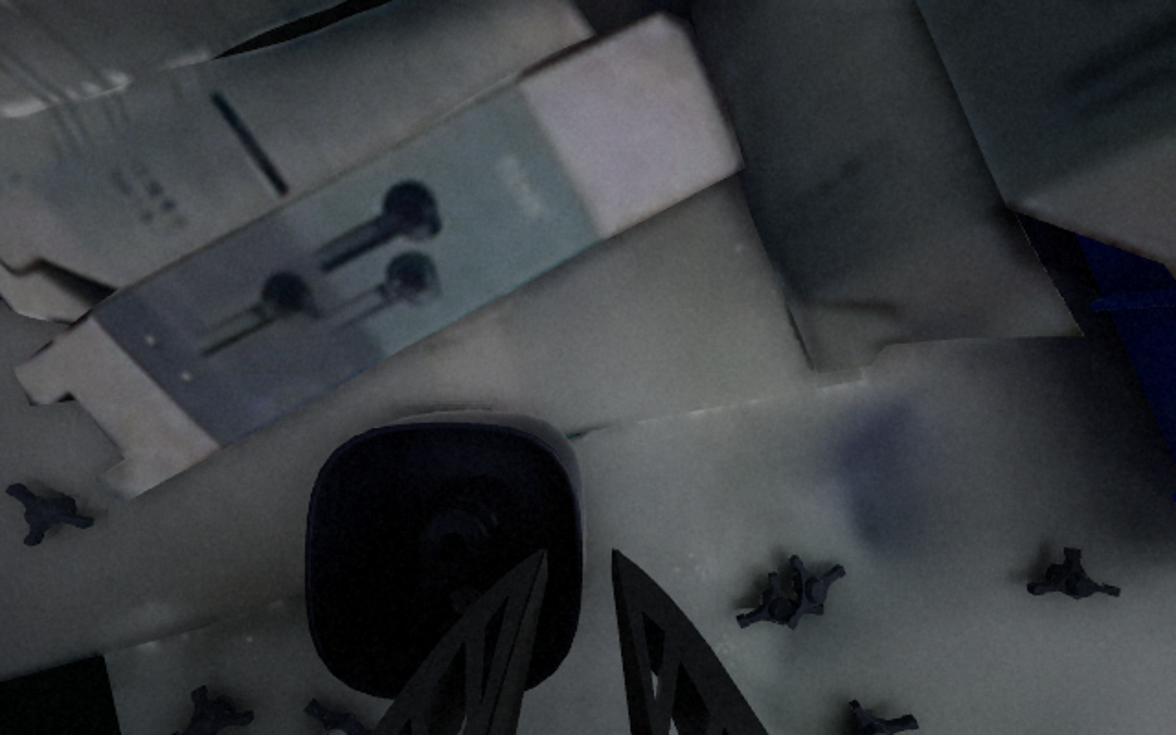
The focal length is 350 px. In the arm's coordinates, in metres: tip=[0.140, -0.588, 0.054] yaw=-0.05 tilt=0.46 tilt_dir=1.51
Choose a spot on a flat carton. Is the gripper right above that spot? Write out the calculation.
Flat carton: pixel (535, 184)
Where the gripper would land: (579, 567)
Gap right in the picture ≈ -0.019 m
Gap up in the picture ≈ 0.138 m
Picture right, in the arm's axes = (cos(yaw), sin(yaw)) = (cos(-0.05), sin(-0.05)) = (0.999, -0.050)
Picture up, in the arm's axes = (-sin(yaw), cos(yaw)) = (0.050, 0.999)
Move = gap right · picture right + gap up · picture up = -0.019 · (0.999, -0.050) + 0.138 · (0.050, 0.999) = (-0.012, 0.139) m
Goal = tip + move = (0.140, -0.588) + (-0.012, 0.139) = (0.128, -0.449) m
Distance to move = √((-0.012)² + 0.139²) = 0.140 m
Lined up (within 0.02 m)? 0.140 ≥ 0.02, so no
